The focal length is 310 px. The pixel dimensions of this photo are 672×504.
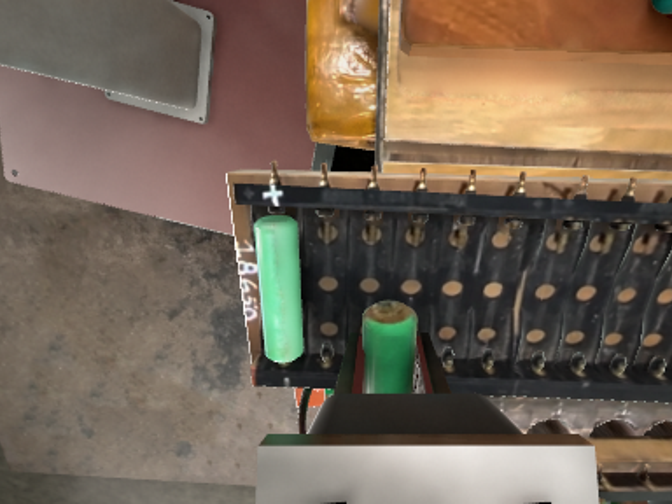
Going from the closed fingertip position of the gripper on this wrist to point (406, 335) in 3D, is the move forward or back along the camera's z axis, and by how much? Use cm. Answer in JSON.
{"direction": "back", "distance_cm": 2.2}

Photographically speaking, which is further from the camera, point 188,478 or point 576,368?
point 188,478

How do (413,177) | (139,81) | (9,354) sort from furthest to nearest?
(9,354)
(139,81)
(413,177)

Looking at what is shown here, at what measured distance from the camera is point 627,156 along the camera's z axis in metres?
0.17

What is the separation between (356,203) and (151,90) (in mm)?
495

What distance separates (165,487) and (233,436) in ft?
1.37

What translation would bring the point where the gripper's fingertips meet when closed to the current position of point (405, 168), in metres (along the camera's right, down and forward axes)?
(0.018, -0.090, 0.050)

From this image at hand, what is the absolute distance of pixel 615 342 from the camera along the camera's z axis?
0.14 m

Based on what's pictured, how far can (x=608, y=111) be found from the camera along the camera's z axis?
0.511ft

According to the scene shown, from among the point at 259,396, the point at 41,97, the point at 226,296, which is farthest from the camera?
the point at 259,396

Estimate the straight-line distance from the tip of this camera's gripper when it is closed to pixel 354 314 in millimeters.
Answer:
39

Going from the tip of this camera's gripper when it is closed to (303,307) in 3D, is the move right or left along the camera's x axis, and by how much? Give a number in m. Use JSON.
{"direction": "left", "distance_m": 0.037}

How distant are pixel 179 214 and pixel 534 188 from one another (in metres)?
0.68

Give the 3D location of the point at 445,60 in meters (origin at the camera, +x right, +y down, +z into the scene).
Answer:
(0.062, -0.105, 0.162)

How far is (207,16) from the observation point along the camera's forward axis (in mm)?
551

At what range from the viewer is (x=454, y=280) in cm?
14.6

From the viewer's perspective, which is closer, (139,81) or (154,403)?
(139,81)

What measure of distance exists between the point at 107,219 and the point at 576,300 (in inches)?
47.62

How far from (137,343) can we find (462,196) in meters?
1.32

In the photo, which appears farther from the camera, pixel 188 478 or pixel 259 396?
pixel 188 478

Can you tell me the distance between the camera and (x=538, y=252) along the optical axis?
13.3 cm

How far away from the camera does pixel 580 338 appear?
0.14 meters

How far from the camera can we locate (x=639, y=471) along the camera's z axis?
15.9 centimetres

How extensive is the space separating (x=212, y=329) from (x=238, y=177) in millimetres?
1079

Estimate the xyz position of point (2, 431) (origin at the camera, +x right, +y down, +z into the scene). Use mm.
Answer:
(-1241, 685, 1384)

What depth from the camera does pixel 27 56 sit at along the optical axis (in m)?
0.33

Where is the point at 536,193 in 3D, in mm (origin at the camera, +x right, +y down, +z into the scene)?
(92, -27, 128)
